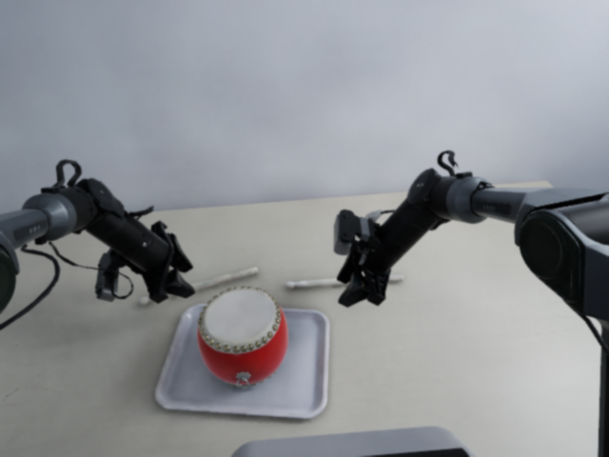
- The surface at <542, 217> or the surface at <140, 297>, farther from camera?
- Between the surface at <542, 217> and the surface at <140, 297>, the more distant from the lens is the surface at <140, 297>.
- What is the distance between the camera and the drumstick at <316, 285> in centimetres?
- The camera is separated from the drumstick at <316, 285> by 79.6 centimetres.
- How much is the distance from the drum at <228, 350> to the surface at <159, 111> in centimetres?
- The actual distance between the drum at <228, 350> and the surface at <159, 111> is close to 50.6 centimetres.
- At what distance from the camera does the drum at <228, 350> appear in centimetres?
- From the viewpoint of this photo, the drum at <228, 350> is 58.0 centimetres away.
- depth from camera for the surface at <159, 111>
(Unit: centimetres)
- By my estimate, the surface at <159, 111> is 82.7 centimetres from the camera.
